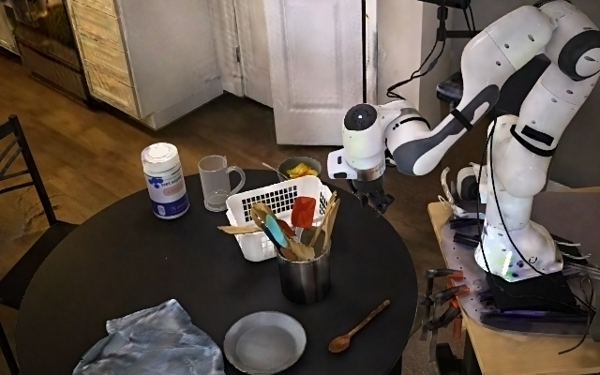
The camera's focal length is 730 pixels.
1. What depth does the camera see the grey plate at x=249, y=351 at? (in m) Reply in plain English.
1.78 metres from the camera.
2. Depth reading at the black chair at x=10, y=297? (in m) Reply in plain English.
2.47 metres, roughly.
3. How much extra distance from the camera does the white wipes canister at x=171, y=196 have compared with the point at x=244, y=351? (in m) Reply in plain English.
The gap is 0.39 metres.
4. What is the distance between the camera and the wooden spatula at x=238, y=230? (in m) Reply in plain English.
Somewhere near 1.95 metres.
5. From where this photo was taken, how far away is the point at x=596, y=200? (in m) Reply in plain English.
The camera is 2.18 metres from the point at x=596, y=200.
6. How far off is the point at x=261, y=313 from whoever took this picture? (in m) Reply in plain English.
Estimated at 1.86 metres.
